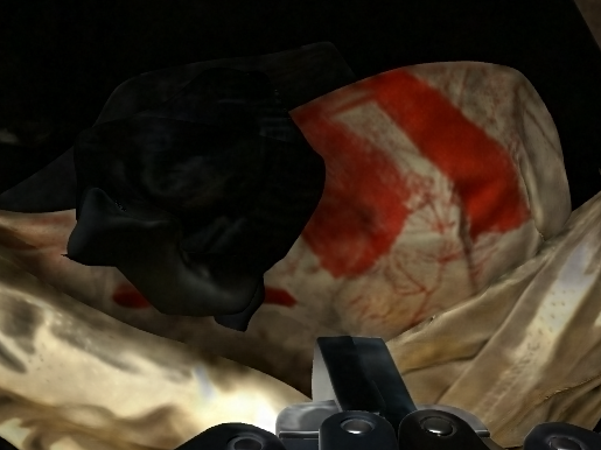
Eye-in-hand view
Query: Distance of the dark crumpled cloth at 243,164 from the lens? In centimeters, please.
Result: Depth: 24.5 centimeters.
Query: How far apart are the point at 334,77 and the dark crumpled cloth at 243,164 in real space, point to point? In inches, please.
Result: Estimated: 3.3 inches.
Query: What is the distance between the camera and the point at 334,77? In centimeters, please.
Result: Roughly 31.1 centimeters from the viewpoint.
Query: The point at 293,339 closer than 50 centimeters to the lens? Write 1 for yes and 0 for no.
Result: 1
